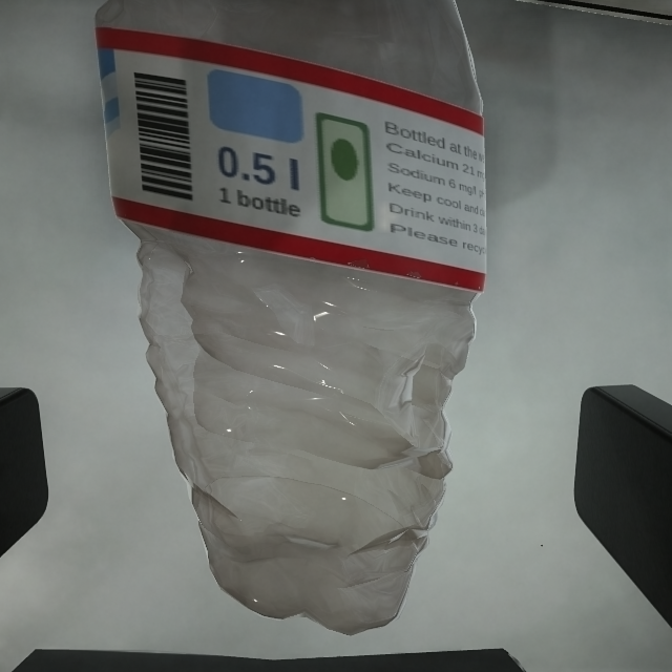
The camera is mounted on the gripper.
[request] Depth to the crushed water bottle at [244, 131], please. (in cm) Leave out the unit.
[reply] 11.4
[request] Distance from pixel [128, 299] to the crushed water bottle at [244, 131] in cm? Leave out the unit.
[reply] 7.5
[request] Please determine how far apart pixel [582, 657] and pixel [612, 548] are. (in cm) Leave out the unit.
[reply] 13.4
[request] Not the pixel distance, the real one: how far is pixel [476, 671] from pixel [163, 576] in cm? Leave out the unit.
[reply] 17.1
[request] How far off is pixel [582, 657] from whoever took this picture in cm? Leave out the unit.
[reply] 19.2
[request] Range to pixel [163, 576] in cm? Leave out the unit.
[reply] 18.6
[request] Okay, pixel [281, 216] versus pixel [128, 299]: which one's closer to the camera?
[reply] pixel [281, 216]
